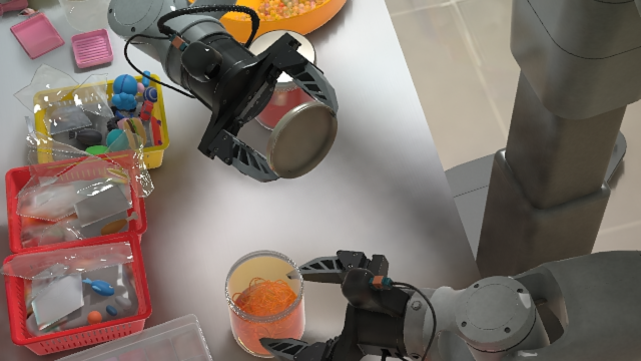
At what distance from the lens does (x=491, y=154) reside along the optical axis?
2.357m

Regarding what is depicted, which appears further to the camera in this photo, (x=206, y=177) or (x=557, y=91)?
(x=206, y=177)

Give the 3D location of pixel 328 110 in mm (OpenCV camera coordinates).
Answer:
(7, -68, 1245)

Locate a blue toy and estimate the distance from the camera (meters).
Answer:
(127, 87), 1.529 meters

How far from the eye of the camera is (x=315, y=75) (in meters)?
1.254

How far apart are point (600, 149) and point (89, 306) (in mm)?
635

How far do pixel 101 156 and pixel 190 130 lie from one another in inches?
5.33

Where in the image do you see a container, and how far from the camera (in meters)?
(84, 212), 1.440 meters

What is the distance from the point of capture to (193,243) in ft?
4.888

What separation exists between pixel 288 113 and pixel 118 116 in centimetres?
38.7

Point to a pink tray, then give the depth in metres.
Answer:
(26, 32), 1.669 metres

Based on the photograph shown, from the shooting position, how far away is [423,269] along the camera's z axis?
1.466 metres

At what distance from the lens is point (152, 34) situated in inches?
52.70

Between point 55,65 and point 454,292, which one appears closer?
point 454,292

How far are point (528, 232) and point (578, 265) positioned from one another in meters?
0.403

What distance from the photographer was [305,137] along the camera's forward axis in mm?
1245

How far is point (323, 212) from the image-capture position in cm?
151.1

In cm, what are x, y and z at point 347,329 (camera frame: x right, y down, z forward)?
(2.7, 15.1, 129.5)

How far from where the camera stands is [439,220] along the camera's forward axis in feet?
4.927

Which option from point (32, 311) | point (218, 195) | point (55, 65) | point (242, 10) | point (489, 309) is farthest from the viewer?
point (55, 65)
